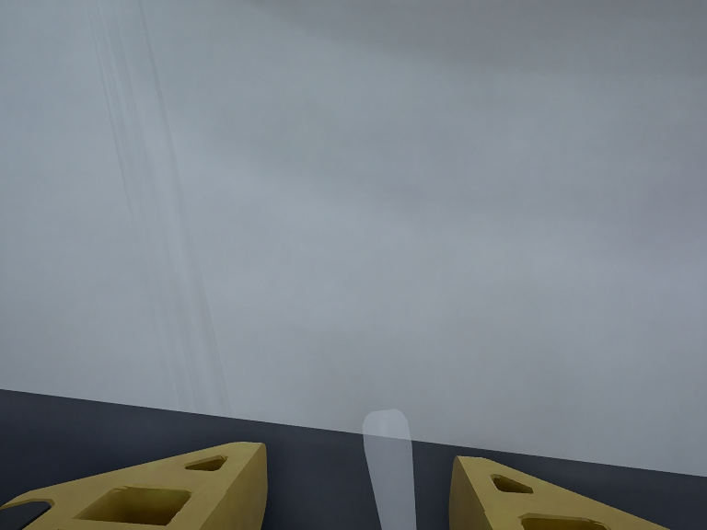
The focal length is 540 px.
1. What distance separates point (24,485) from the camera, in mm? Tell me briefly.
About 107 millimetres from the camera.
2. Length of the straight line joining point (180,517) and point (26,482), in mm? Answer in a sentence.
I'd say 61 millimetres.
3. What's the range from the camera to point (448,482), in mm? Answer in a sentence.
It's 102 millimetres away.
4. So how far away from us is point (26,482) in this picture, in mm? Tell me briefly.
107 millimetres from the camera.
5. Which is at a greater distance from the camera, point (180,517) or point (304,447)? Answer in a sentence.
I'd go with point (304,447).
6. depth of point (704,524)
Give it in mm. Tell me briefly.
Maybe 98 millimetres.
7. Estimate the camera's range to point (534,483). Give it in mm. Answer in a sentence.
It's about 80 millimetres away.
